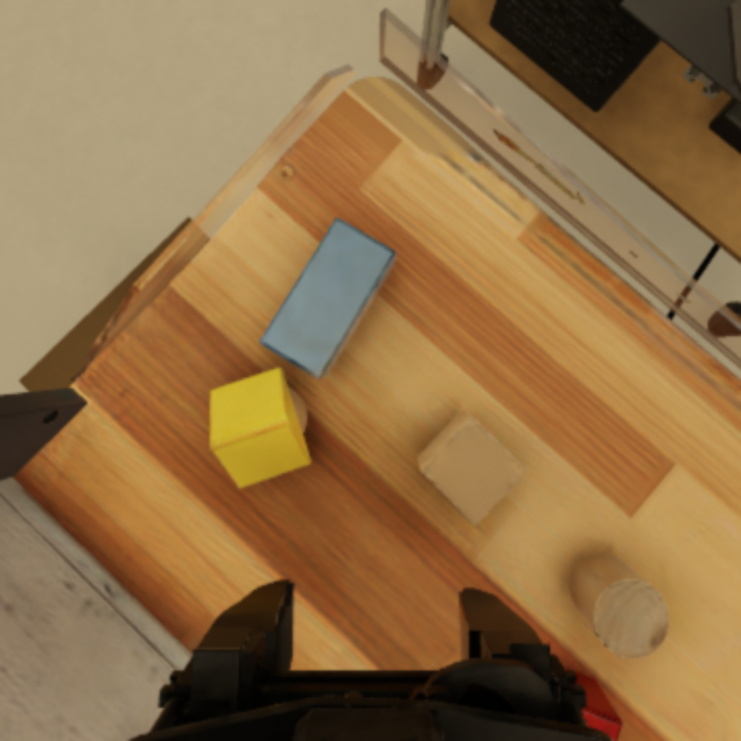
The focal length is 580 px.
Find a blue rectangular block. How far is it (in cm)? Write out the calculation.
Location: (339, 279)
Opposite edges: (290, 362), (369, 234)
Size in the image = √((369 − 290)² + (362 − 234)²) = 150 px
True size ≈ 6.0 cm
Distance from the camera = focal length × true size ÷ size in the image = 580 × 6.0 ÷ 150 = 23.2 cm
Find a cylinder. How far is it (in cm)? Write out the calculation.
Location: (638, 625)
Opposite edges: (593, 629), (644, 579)
Size in the image = √((644 − 593)² + (629 − 579)²) = 71 px
True size ≈ 2.7 cm
Distance from the camera = focal length × true size ÷ size in the image = 580 × 2.7 ÷ 71 = 22.1 cm
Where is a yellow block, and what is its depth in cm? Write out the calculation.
Location: (239, 424)
Opposite edges: (236, 380), (269, 479)
Size in the image = √((269 − 236)² + (479 − 380)²) = 104 px
True size ≈ 4.0 cm
Distance from the camera = focal length × true size ÷ size in the image = 580 × 4.0 ÷ 104 = 22.3 cm
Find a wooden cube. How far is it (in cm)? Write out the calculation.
Location: (480, 455)
Opposite edges: (438, 434), (501, 498)
Size in the image = √((501 − 438)² + (498 − 434)²) = 90 px
True size ≈ 3.7 cm
Distance from the camera = focal length × true size ÷ size in the image = 580 × 3.7 ÷ 90 = 23.8 cm
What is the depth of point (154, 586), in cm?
25.0
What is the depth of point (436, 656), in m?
0.246
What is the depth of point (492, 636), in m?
0.146
